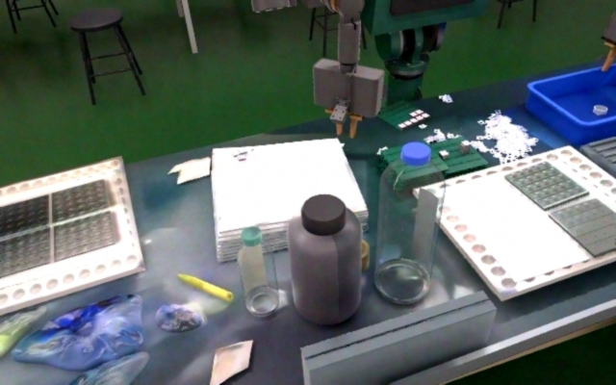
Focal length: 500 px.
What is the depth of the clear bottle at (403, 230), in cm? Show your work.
Physical size ~ 9.5 cm
Endpoints: (377, 228), (437, 234)
Size in pixels = sqrt((437 - 377)**2 + (234 - 228)**2) = 60 px
Distance = focal length * physical size / size in pixels = 500 * 9.5 / 60 = 79.2 cm
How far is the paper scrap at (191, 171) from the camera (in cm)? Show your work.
Physical size ~ 7.8 cm
Endpoints: (178, 175), (209, 166)
Size in pixels = sqrt((209 - 178)**2 + (175 - 166)**2) = 32 px
Distance = focal length * physical size / size in pixels = 500 * 7.8 / 32 = 121.9 cm
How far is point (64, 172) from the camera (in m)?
1.219
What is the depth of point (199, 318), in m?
0.882
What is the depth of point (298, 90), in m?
3.053
